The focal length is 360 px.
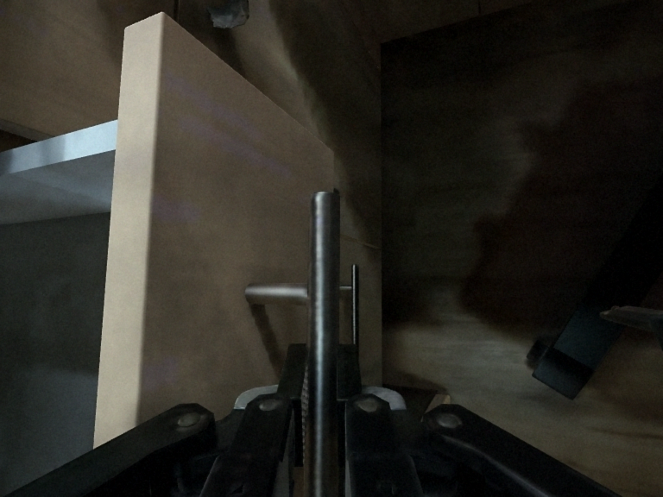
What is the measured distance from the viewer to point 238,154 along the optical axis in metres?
0.14

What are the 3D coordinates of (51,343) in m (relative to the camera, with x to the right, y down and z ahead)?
(-0.211, 0.072, 0.271)

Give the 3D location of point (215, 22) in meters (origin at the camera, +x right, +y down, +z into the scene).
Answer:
(-0.107, -0.208, 0.333)

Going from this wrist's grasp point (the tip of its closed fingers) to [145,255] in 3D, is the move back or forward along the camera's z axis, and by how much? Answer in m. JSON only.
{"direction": "back", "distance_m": 0.033}

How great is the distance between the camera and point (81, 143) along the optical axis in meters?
0.15

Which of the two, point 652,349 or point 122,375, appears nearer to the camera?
point 122,375

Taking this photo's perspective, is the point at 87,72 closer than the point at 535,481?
No

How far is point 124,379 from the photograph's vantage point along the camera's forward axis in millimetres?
101

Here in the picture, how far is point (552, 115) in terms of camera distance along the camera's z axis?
800mm

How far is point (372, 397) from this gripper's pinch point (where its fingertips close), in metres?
0.04

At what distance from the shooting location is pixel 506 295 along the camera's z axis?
800mm

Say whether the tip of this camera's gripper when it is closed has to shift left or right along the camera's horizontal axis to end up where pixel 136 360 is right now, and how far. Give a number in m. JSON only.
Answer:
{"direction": "left", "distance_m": 0.050}

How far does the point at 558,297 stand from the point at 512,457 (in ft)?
2.69

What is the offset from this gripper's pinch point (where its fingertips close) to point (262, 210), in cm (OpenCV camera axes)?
(-2.6, -6.2, 1.7)

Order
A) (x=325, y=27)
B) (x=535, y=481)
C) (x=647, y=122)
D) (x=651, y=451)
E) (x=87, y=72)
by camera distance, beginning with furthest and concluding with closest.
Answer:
(x=647, y=122) > (x=651, y=451) > (x=325, y=27) > (x=87, y=72) > (x=535, y=481)

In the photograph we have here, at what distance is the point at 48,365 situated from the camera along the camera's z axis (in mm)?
270

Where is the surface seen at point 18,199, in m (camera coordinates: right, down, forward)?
(-0.194, -0.030, 0.224)

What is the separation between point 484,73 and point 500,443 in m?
0.98

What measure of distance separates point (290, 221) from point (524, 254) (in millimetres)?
763

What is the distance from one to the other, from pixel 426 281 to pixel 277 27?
24.80 inches

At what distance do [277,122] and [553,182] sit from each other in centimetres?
80.5

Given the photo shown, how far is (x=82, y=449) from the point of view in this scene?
245mm

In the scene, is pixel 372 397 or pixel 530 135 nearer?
pixel 372 397

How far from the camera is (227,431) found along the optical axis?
89 mm

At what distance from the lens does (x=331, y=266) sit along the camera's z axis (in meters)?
0.13

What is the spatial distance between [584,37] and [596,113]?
177mm

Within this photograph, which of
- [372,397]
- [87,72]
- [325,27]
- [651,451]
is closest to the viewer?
[372,397]
